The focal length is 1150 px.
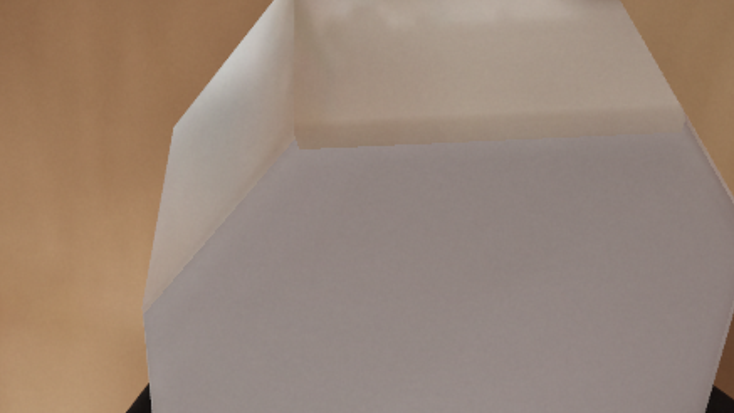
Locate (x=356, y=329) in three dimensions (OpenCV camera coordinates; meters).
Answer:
(-0.001, 0.007, 0.068)

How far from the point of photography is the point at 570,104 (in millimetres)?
63

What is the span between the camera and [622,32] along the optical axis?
2.78 inches

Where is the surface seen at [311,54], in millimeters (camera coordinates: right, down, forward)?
(-3, -9, 69)

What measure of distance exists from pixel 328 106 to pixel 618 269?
19mm

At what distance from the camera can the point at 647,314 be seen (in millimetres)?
68

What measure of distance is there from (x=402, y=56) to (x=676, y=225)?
0.018 metres

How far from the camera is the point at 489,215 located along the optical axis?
64 mm

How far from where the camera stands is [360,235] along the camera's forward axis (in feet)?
0.211

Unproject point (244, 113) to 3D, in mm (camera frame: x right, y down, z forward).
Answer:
(-8, -6, 72)

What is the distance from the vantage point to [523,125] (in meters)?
0.062

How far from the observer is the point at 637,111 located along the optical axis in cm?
6.2

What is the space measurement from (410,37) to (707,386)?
0.028 metres

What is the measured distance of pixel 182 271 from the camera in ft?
0.216

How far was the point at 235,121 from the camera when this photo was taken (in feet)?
0.238

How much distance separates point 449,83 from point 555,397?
21 millimetres
